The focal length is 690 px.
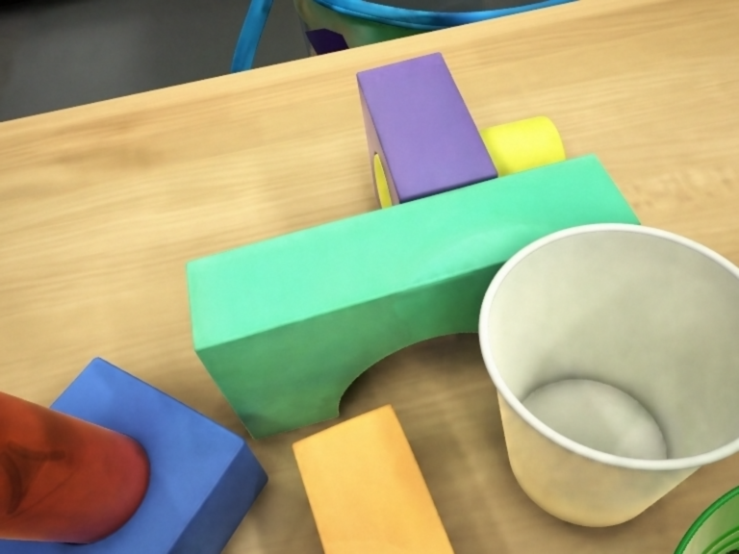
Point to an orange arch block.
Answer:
(371, 450)

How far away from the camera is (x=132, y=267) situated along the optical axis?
341mm

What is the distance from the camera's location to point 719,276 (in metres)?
0.202

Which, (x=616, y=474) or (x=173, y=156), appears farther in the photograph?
(x=173, y=156)

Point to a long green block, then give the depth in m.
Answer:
(253,325), 0.222 m

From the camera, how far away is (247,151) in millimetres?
380

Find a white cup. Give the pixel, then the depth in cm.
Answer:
[560, 341], 25.3 cm

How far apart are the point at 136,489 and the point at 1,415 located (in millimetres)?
70

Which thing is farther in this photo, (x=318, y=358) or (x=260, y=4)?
(x=260, y=4)

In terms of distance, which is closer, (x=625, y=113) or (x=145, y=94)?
(x=625, y=113)

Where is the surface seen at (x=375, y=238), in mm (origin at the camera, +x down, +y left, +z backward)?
(-13, -2, -237)

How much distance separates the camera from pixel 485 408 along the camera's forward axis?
27.7 cm

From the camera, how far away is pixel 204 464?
237 millimetres

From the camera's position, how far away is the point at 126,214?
1.190 feet

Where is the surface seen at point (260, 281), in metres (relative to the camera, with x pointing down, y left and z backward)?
(0.001, 0.037, -0.232)

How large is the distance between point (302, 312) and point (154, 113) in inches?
9.42

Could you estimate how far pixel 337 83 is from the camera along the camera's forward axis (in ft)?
1.327

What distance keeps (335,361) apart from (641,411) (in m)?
0.117

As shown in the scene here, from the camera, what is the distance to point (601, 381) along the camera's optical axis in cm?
27.0

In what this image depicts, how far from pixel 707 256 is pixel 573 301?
47mm

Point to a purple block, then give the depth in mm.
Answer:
(422, 109), 271 mm
